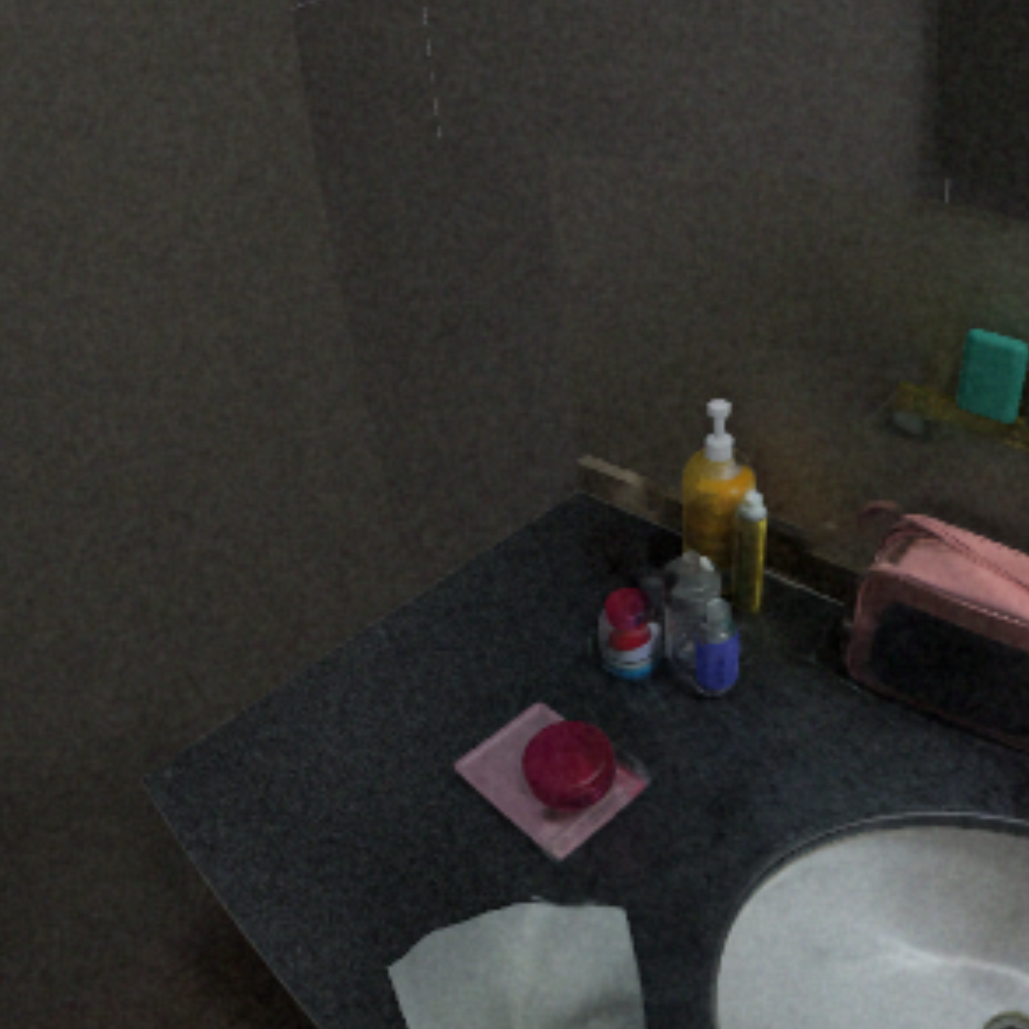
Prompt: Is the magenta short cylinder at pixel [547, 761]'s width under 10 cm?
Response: Yes.

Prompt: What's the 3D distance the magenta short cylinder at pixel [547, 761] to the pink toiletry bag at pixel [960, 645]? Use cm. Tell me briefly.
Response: Best guess: 33.5 cm.

